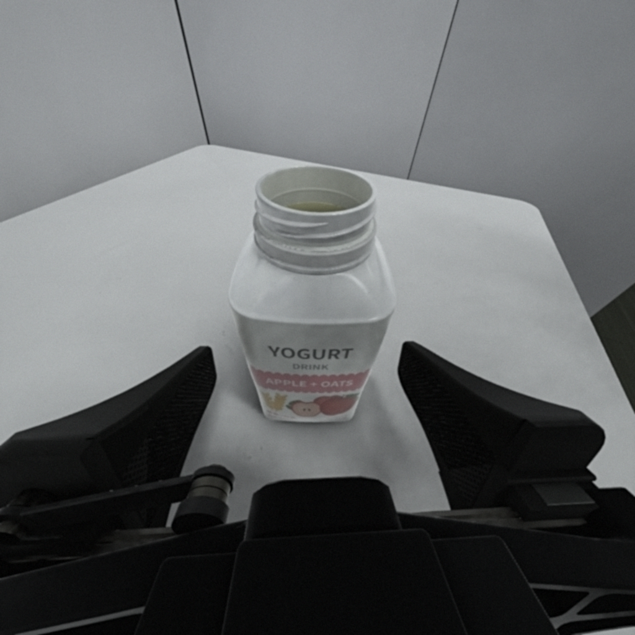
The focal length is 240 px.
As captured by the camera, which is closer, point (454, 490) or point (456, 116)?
point (454, 490)

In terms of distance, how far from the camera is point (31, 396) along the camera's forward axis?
0.149 meters

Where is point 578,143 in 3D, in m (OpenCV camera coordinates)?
(0.350, -0.233, 0.326)

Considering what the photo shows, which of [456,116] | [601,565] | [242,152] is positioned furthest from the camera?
[242,152]

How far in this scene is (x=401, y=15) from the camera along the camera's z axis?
304 mm

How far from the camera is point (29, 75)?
0.866 feet

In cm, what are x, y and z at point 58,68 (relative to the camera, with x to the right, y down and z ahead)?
(-30.0, -28.8, 28.1)

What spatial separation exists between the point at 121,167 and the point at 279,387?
1.538 ft

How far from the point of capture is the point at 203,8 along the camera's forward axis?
36.1 cm

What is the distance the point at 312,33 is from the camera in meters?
0.342

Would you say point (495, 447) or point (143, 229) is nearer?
point (495, 447)

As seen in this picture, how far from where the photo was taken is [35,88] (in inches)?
10.65

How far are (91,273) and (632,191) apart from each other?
67.1 centimetres

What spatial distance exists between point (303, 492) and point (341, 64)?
507 mm

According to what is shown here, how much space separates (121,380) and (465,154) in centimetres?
50.7

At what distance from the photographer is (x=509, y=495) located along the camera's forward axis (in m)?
0.064

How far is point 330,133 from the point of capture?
0.416 meters

